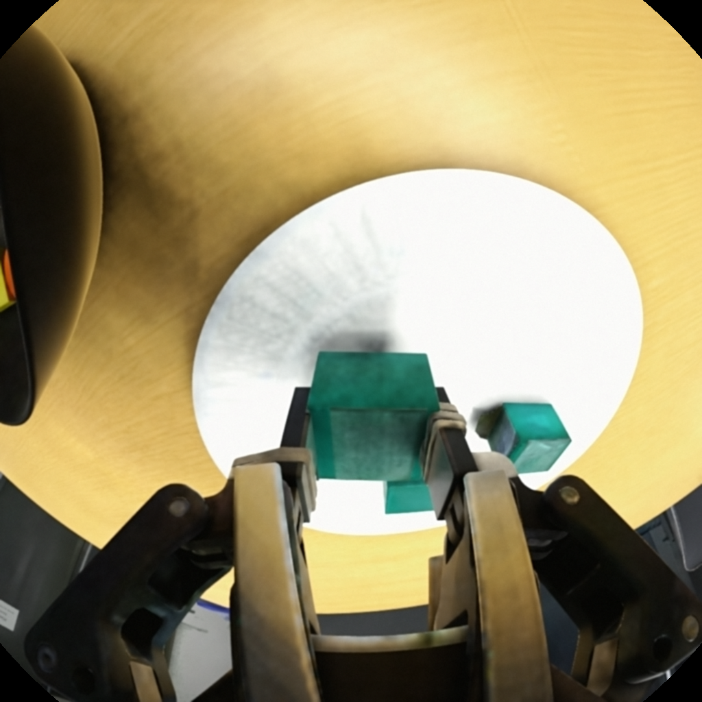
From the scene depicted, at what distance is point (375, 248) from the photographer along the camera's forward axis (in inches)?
3.61

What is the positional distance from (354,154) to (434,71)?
4.1 cm

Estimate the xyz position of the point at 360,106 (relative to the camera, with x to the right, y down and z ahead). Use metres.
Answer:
(0.003, -0.077, 0.078)

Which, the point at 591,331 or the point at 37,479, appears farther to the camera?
the point at 37,479

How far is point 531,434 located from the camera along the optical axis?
12.8 centimetres

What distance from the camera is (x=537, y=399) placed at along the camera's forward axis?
0.147 meters

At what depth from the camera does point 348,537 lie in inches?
9.77

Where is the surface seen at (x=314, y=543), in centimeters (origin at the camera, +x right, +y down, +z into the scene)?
(-3.5, 18.2, 25.9)

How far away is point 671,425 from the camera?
17.7 cm

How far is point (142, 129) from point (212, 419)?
12.2 cm

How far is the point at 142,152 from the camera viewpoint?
0.268 ft

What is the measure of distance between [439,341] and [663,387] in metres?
0.197

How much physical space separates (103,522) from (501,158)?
562mm

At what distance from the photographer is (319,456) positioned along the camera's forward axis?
9.8cm

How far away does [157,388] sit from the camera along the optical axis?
0.147 m

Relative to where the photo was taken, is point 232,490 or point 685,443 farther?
point 685,443

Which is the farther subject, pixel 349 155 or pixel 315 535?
pixel 315 535
